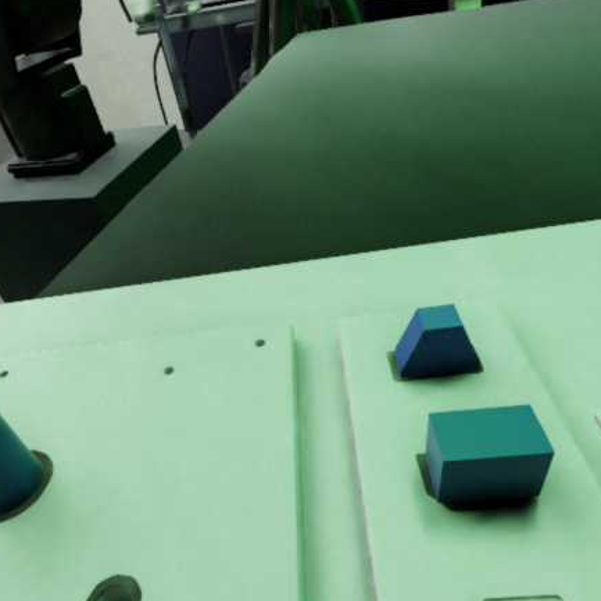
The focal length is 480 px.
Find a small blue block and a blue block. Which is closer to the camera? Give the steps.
Small blue block: at (435, 326), depth ~ 12.3 cm
Blue block: at (519, 444), depth ~ 9.4 cm
Depths: 9.4 < 12.3
Closer to the camera: blue block
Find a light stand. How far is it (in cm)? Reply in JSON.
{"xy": [282, 0], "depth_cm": 60.3}
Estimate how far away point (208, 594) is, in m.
0.098
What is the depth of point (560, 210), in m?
0.211
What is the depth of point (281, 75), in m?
0.481
